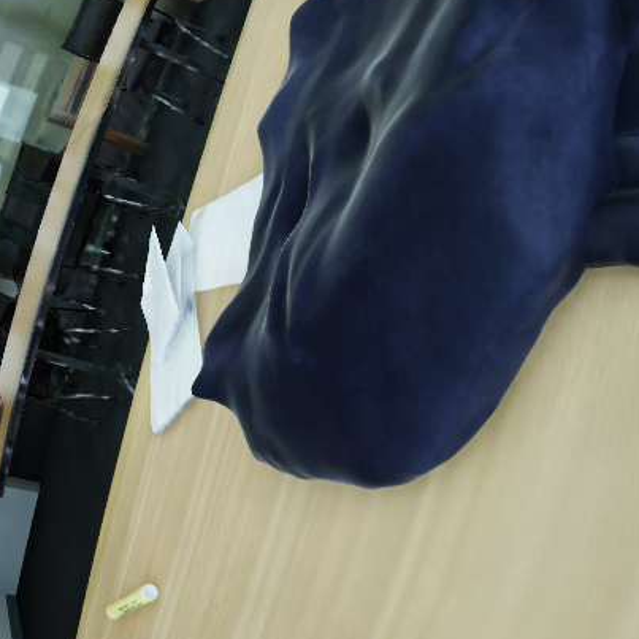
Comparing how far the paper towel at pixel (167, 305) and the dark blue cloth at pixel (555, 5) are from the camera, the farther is the paper towel.
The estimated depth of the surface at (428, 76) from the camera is 27cm.
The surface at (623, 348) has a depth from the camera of 23cm.
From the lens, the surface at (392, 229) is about 26cm away.
